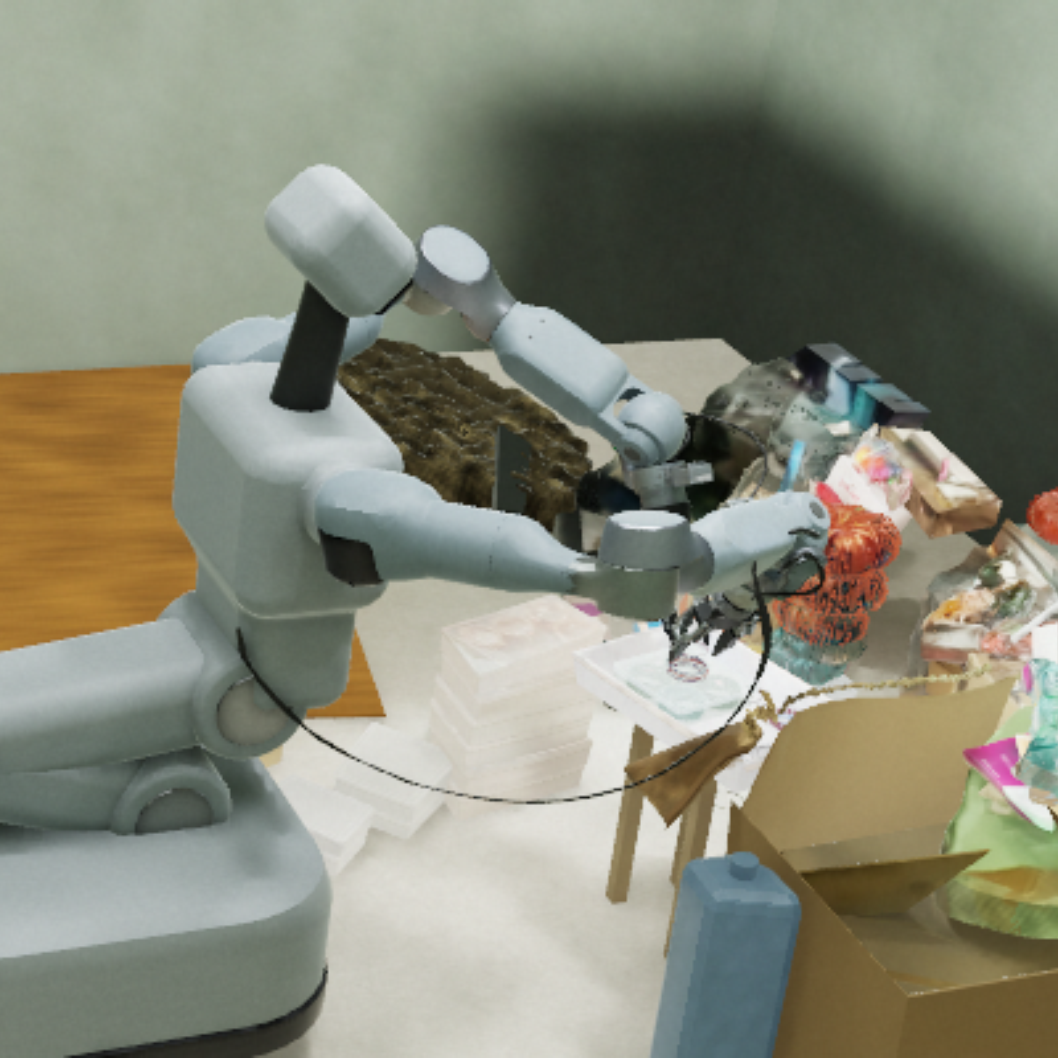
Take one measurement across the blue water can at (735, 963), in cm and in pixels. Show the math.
Physical size ≈ 15.6 cm
Edges: (668, 952), (787, 973)
Apparent size = √((787 − 668)² + (973 − 952)²) = 121 px
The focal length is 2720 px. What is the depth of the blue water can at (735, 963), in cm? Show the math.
Depth = focal length × physical size ÷ apparent size = 2720 × 15.6 ÷ 121 = 350.7 cm
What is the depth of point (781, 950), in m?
3.326
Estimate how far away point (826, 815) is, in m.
3.589
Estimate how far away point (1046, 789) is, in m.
3.407
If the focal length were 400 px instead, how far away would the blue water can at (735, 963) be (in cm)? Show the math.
Depth = focal length × physical size ÷ apparent size = 400 × 15.6 ÷ 121 = 51.6 cm
